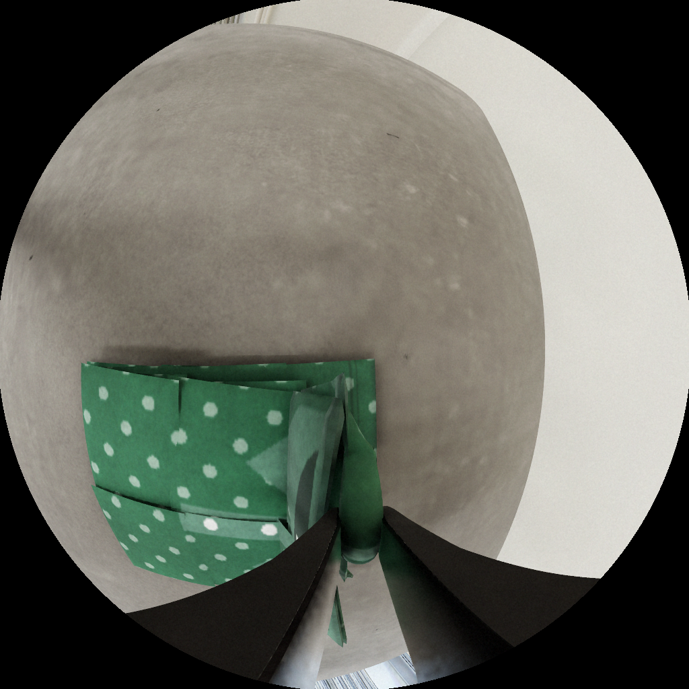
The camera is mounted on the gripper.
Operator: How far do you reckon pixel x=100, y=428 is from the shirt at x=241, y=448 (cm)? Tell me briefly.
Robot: roughly 9.7 cm
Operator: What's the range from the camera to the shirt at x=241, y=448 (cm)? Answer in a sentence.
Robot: It's 11.3 cm away.
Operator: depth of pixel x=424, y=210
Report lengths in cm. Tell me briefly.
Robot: Depth: 19.0 cm.
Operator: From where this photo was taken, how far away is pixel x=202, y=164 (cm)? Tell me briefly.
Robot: 12.1 cm, roughly.
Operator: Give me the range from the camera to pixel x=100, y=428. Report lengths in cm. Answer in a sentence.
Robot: The camera is 8.4 cm from pixel x=100, y=428.
